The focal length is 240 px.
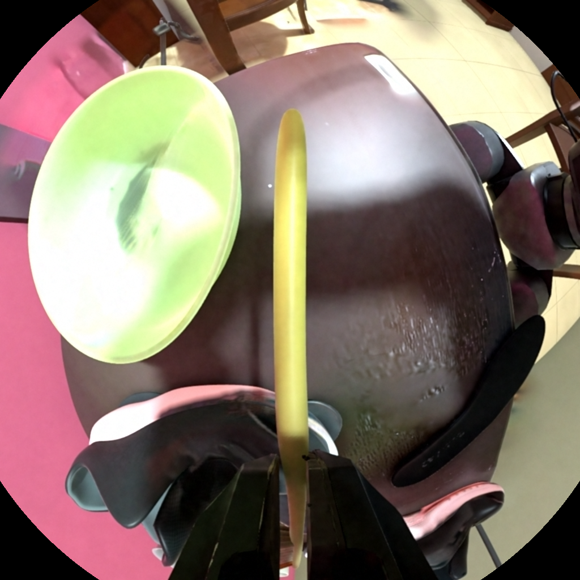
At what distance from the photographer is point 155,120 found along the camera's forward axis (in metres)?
0.138

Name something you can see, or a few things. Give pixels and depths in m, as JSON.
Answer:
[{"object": "black shoe insole", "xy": [498, 395], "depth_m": 0.184}, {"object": "yellow toothbrush", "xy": [295, 182], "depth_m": 0.060}, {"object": "green bowl", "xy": [115, 238], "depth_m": 0.184}]

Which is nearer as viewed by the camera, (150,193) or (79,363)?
(150,193)

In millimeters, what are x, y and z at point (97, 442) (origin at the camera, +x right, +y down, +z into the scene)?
(-194, 153, 150)

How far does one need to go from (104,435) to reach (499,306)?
0.419 m

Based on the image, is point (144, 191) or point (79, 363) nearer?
point (144, 191)

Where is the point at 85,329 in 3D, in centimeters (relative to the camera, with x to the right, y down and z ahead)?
(-14.3, 2.8, 12.3)

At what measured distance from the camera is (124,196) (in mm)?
180

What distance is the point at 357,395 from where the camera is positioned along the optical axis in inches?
7.70

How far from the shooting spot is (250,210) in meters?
0.181

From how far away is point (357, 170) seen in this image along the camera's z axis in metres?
0.172

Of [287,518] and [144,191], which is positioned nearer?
[144,191]

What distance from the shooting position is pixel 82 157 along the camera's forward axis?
125 millimetres

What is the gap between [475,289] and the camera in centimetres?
17.7

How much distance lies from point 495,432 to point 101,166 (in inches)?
21.40

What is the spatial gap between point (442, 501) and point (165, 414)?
39.5 centimetres

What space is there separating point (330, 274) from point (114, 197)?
21.5 centimetres

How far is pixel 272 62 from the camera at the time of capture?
0.160 metres
